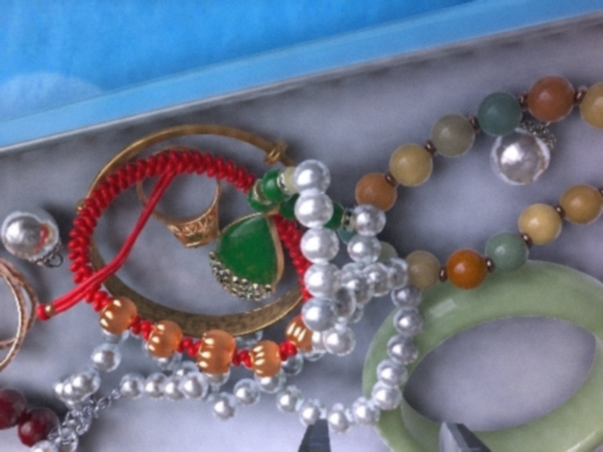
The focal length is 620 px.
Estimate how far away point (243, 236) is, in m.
0.159
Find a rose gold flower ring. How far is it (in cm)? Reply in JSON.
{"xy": [10, 271], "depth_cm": 16.9}
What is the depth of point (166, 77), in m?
0.147
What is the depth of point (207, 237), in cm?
16.1
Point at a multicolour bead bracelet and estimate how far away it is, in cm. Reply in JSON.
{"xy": [445, 138], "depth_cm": 14.5}
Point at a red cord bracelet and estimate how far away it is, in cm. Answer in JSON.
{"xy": [214, 347], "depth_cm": 15.6}
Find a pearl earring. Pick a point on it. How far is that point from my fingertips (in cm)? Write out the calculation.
Where the fingertips would meet: at (381, 428), depth ~ 9.6 cm
Pearl earring: at (529, 139), depth ~ 14.4 cm
Ahead = object depth - fingertip depth = 14.4 - 9.6 = 4.8 cm
Right of the fingertips ~ 4.0 cm
Down from the fingertips ~ -5.2 cm
Distance = sqrt(ahead**2 + right**2 + down**2) = sqrt(4.8**2 + 4.0**2 + (-5.2)**2) = 8.1 cm
